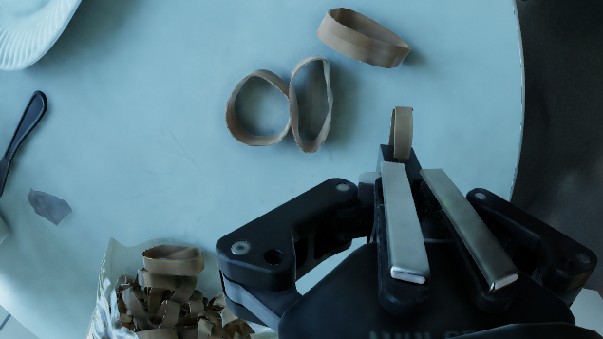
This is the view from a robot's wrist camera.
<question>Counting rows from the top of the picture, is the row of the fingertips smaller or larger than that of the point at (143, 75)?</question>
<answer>larger</answer>
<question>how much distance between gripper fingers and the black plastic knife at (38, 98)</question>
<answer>27.2 centimetres</answer>
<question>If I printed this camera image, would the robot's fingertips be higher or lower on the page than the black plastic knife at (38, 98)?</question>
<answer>lower</answer>
